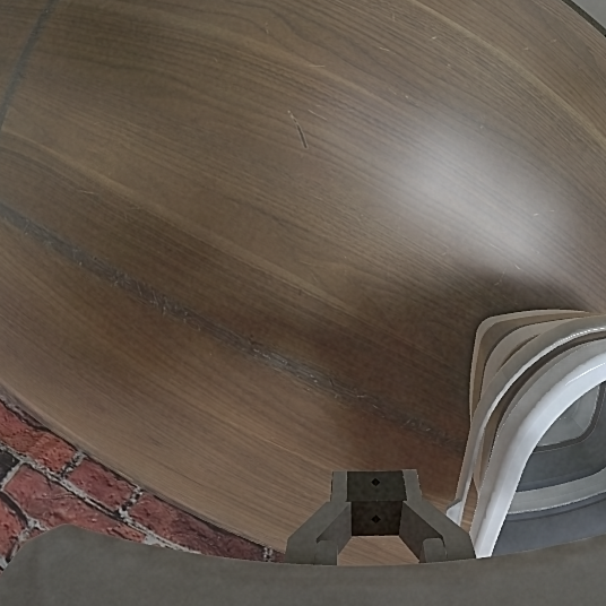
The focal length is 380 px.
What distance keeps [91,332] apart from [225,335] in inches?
6.62

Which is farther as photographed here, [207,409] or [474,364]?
[207,409]

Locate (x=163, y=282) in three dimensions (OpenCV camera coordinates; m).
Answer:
(-0.138, -0.022, 0.355)

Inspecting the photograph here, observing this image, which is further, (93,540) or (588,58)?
(588,58)

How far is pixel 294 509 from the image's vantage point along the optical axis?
1.357ft

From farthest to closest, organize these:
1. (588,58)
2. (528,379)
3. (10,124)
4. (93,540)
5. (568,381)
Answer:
1. (10,124)
2. (588,58)
3. (528,379)
4. (568,381)
5. (93,540)

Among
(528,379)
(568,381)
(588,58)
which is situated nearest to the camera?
(568,381)

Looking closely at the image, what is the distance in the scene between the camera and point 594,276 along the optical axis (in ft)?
0.966

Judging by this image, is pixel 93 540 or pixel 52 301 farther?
pixel 52 301

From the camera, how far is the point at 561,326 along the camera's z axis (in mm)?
143

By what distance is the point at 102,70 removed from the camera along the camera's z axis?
0.304m

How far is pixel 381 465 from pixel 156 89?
45.3 cm

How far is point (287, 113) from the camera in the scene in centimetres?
29.9

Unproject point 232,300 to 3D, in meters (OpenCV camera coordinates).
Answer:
(-0.067, -0.003, 0.350)

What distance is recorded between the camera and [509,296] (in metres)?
0.314

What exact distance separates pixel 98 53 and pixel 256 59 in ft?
0.592

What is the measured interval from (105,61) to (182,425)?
1.331 feet

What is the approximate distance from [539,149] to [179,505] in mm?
588

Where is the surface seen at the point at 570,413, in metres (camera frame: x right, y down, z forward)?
(0.298, 0.119, 0.331)

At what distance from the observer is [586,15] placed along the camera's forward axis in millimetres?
813

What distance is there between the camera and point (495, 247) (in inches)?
11.99

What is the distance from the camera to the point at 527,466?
29.8 centimetres

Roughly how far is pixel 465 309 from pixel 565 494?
0.207 m
